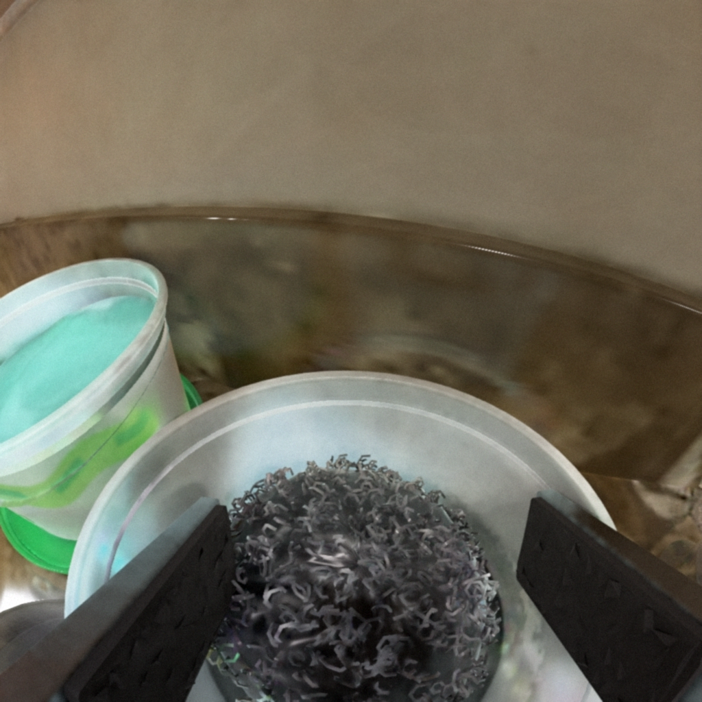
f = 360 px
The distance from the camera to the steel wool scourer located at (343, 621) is 5.5 centimeters.
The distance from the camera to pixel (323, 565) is 6.7 centimeters.
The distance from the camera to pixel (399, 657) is 5.2 centimeters.
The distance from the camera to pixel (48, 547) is 8.6 centimeters.
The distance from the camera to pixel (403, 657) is 5.2 centimeters.
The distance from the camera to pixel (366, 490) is 8.9 centimeters.
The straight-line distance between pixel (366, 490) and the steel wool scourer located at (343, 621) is 3.8 centimeters.
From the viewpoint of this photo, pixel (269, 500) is 8.6 centimeters away.
